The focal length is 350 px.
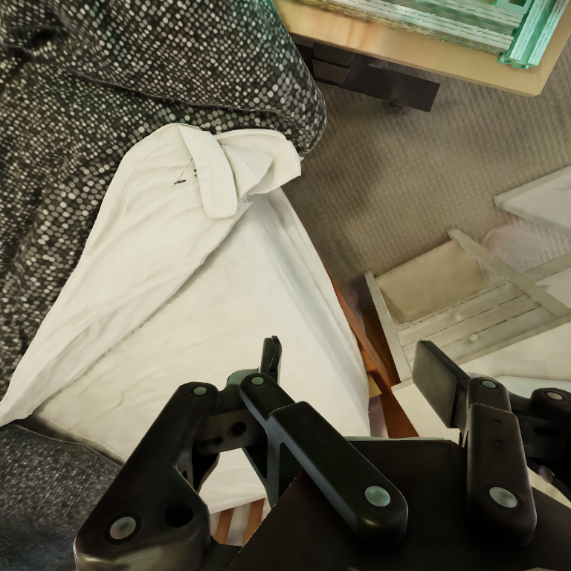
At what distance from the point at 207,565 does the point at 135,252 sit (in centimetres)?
54.0

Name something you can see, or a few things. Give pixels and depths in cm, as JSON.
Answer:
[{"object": "white bedsheet", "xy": [165, 239], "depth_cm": 54.8}]

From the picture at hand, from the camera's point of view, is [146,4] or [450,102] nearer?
[146,4]

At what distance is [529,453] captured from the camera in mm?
115

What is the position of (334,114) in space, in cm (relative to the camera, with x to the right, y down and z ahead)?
(16.1, -55.6, 113.3)

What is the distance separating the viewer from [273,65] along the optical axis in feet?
1.501

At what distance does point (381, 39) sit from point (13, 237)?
0.599 metres

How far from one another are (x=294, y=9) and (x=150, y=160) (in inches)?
11.10

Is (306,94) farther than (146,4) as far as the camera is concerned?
Yes

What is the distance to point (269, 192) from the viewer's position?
28.21 inches

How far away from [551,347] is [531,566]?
76.0 centimetres

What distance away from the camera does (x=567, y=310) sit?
688mm

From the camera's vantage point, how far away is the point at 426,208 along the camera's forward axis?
1.233m

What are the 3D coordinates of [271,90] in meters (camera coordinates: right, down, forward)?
(-0.019, -0.266, 0.474)

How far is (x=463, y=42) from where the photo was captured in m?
0.447

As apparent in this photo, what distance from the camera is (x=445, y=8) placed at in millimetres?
417

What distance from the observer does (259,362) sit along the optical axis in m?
0.683

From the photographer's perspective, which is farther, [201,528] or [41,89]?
[41,89]
